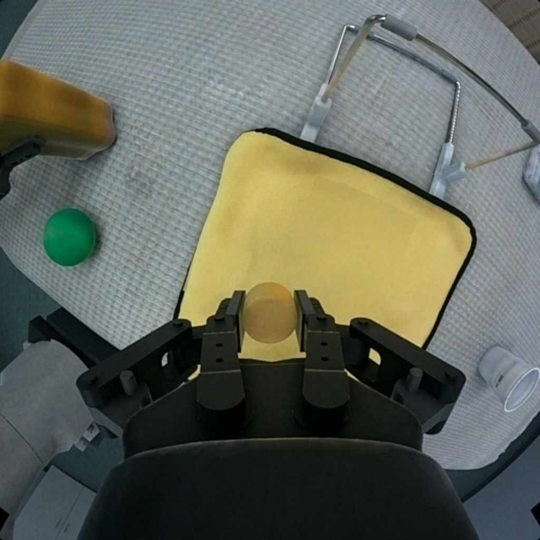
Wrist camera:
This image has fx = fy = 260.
[request] For the white cup near x=501, y=363, what's the left/right correction for the gripper? Tell me briefly.
[reply] Something like 319 mm to the right.
[request] How should the TCP move vertically in its camera image, up or down, to point straight at the green ball near x=68, y=236? Tell me briefly.
[reply] Up, in the camera frame.
[request] The green ball near x=68, y=236 is to the right of the end effector, true? Reply YES or NO.
[reply] NO
